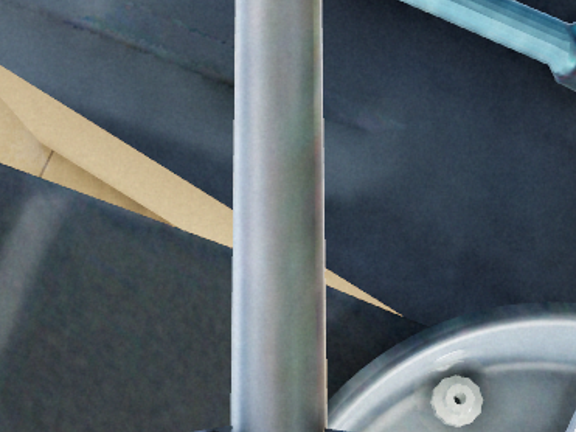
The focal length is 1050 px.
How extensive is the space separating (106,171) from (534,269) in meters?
0.472

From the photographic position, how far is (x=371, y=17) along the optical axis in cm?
45.2

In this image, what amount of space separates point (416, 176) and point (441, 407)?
5.72 inches

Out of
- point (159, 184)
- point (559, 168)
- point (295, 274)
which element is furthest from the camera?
point (159, 184)

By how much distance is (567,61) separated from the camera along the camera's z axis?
1.368 feet

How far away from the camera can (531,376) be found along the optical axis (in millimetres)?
314

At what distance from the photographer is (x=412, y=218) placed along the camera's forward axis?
426 millimetres

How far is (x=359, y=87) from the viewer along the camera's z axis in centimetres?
44.2

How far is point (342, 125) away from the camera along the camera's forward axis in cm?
43.7

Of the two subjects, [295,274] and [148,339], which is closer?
[295,274]

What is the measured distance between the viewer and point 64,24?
45.2 centimetres

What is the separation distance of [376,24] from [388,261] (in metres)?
0.105

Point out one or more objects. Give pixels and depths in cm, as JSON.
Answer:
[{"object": "small nut", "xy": [451, 414], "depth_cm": 30.3}]

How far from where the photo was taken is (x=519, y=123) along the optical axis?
0.438 meters

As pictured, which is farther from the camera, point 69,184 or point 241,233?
point 69,184

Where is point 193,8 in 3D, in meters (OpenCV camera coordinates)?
(-0.041, -0.089, 0.452)

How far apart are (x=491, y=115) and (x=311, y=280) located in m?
0.310

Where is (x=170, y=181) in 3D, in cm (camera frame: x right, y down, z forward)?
(-7.5, -2.2, 66.3)
